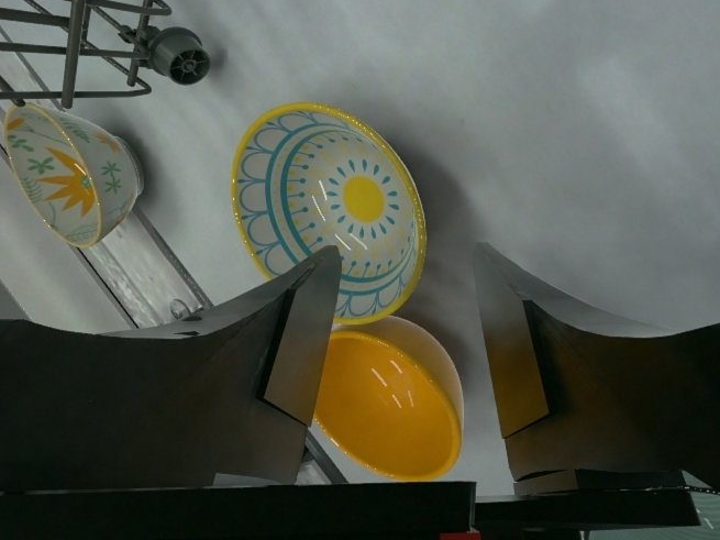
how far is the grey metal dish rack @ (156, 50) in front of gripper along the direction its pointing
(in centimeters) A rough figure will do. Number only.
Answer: 14
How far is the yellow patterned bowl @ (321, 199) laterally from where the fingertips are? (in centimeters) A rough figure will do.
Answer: 5 left
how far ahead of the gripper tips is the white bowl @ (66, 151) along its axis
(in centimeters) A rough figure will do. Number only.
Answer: 18
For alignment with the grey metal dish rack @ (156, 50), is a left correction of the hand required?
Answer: yes
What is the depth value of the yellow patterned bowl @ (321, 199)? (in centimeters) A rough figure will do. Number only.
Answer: 24
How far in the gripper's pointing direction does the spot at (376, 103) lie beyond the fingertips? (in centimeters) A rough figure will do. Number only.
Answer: 11
